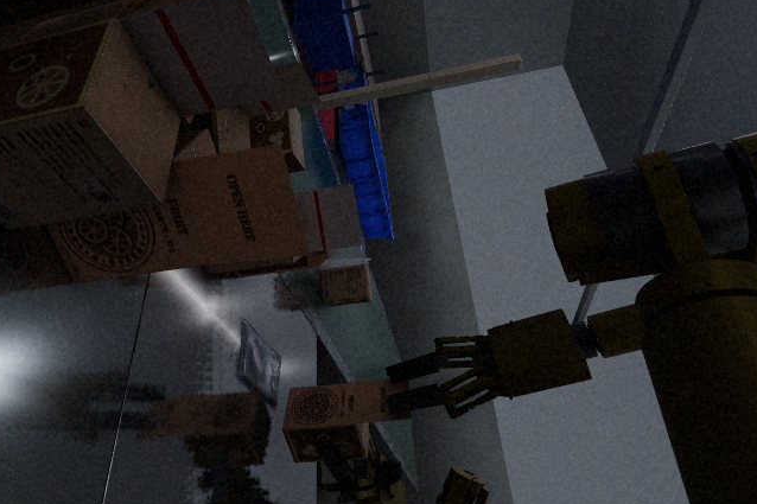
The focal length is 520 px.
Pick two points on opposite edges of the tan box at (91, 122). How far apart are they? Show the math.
Actual size ~ 9.9 cm
Opposite edges: (67, 29), (116, 212)
Size in the image = sqrt((116 - 67)**2 + (212 - 29)**2) = 189 px
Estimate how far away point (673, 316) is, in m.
0.298
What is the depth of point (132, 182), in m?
0.272
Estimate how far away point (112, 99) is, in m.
0.252
